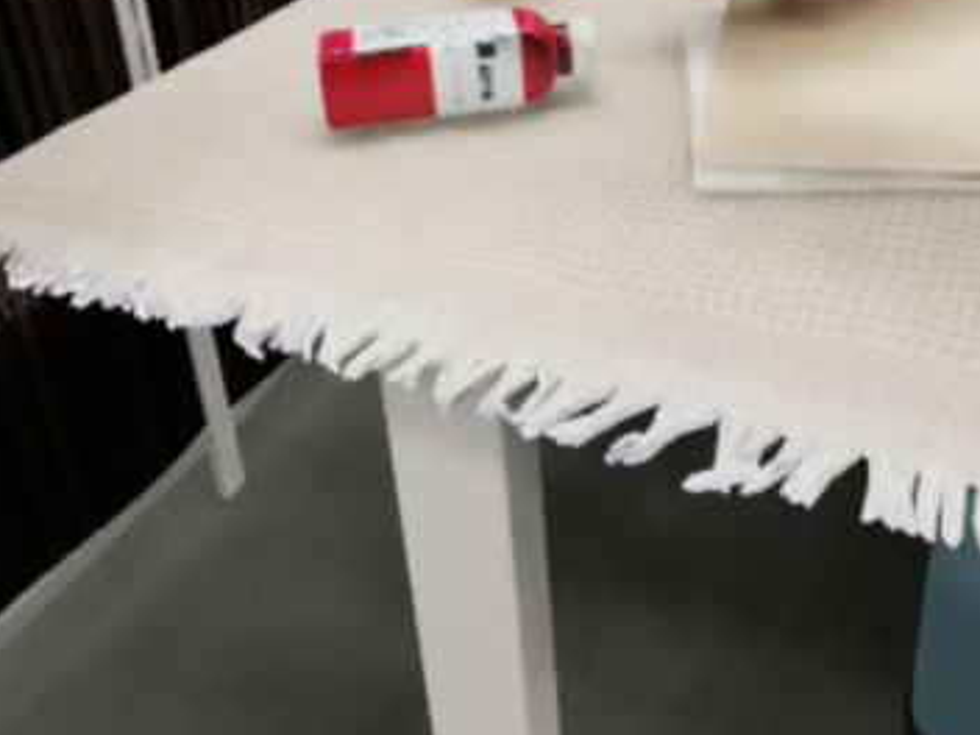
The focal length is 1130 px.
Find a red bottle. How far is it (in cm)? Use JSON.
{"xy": [457, 65], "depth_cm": 74.8}
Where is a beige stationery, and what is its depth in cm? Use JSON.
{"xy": [775, 84], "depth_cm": 71.7}
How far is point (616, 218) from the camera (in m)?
0.62
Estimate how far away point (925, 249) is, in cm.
54.6
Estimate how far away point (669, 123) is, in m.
0.72
